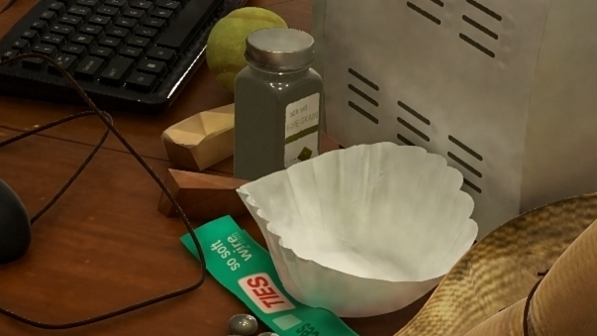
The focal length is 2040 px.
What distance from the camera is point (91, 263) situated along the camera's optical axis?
48.45 inches

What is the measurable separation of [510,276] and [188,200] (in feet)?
0.775

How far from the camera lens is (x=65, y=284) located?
47.50 inches

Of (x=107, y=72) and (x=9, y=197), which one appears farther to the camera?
(x=107, y=72)

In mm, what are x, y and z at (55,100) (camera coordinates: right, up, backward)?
(-169, 47, -1426)

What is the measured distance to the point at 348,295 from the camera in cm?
115.4

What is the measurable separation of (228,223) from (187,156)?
9.5 centimetres

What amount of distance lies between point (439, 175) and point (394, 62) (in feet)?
0.250

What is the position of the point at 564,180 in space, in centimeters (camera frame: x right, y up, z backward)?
(15.4, -0.7, -117.9)

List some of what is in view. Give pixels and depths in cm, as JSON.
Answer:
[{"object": "thin black cable", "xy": [202, 278], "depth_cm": 121.6}, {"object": "tan faceted block", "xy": [193, 150], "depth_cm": 133.0}, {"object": "white fluted paper filter", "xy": [326, 237], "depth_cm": 125.0}, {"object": "glass bead", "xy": [234, 324], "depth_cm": 115.9}]

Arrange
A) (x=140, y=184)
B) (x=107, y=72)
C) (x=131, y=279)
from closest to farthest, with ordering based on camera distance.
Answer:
(x=131, y=279) → (x=140, y=184) → (x=107, y=72)

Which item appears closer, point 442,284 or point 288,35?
point 442,284

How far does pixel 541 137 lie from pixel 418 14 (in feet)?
0.381

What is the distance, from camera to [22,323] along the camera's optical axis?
116.6 centimetres

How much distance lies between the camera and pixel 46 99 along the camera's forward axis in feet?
4.684

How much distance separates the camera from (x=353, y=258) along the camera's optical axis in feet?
4.070

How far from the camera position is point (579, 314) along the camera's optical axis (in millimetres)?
1009

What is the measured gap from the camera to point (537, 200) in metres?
1.173
